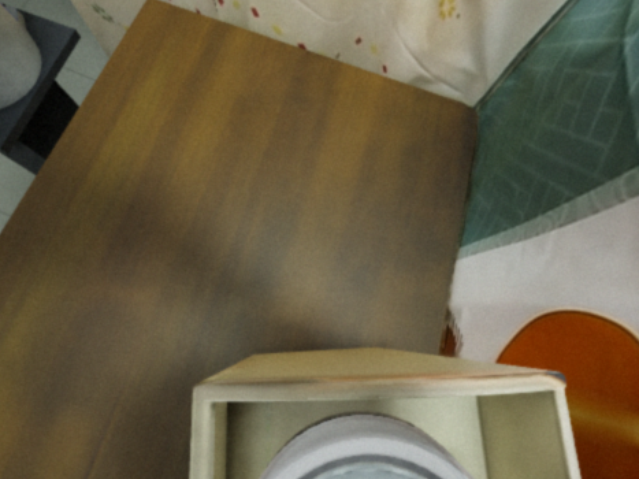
The picture puts point column 28, row 66 at a depth of four hundred forty-three millimetres.
From the lens, point column 605, row 26 is about two hundred fifty-eight millimetres away.
Taking depth into account, point column 28, row 66 and point column 318, row 236 are four hundred thirty millimetres apart.
The range from the camera to point column 456, row 134 is four hundred ninety-nine millimetres.
The camera is separated from point column 129, row 41 by four hundred ninety-four millimetres.
The distance from point column 605, row 26 to point column 456, row 134 is two hundred forty-two millimetres.
Seen from the camera, of point column 210, row 39 and point column 318, row 236 the further one is point column 210, row 39.
